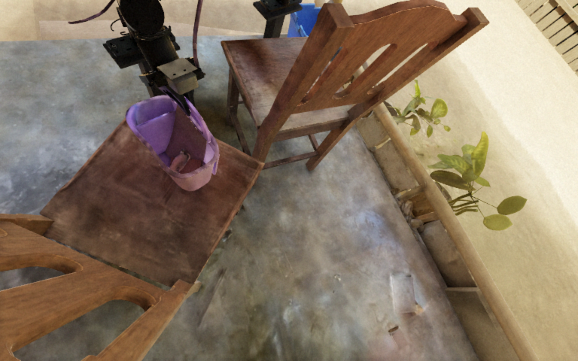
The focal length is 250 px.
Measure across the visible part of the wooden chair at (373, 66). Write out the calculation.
True span ≈ 100.4 cm
Opposite edges: (226, 120), (486, 25)
Span in the image = √((486 − 226)² + (120 − 25)²) = 277 px
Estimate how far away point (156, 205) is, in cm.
67.1
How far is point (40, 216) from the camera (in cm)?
58.3
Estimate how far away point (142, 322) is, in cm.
34.9
